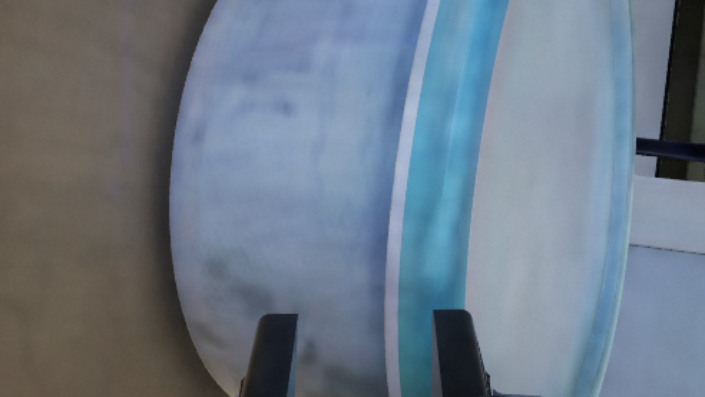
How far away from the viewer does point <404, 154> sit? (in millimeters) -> 194 millimeters from the camera.
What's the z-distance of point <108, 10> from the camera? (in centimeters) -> I'd say 21.6 centimeters.
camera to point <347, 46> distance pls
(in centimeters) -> About 21.6 centimeters.
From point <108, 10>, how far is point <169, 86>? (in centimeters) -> Best guess: 2.7 centimeters.
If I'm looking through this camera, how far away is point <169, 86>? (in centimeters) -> Its depth is about 23.8 centimeters.
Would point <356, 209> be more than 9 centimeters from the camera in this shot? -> yes
